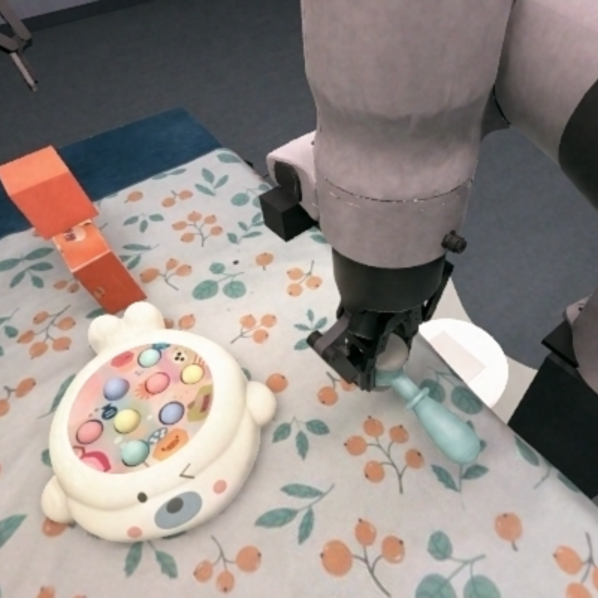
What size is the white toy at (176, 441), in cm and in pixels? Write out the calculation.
True size ≈ 20.2 cm
Endpoints: (62, 396), (249, 470)
Size in pixels = √((249 - 62)² + (470 - 396)²) = 201 px
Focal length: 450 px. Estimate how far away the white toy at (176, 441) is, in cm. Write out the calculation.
Depth = focal length · true size / size in pixels = 450 · 20.2 / 201 = 45.2 cm
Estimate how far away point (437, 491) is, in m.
0.429
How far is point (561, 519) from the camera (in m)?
0.411
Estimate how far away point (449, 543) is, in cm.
40.1
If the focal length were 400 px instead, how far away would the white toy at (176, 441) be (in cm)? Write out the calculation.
Depth = focal length · true size / size in pixels = 400 · 20.2 / 201 = 40.2 cm
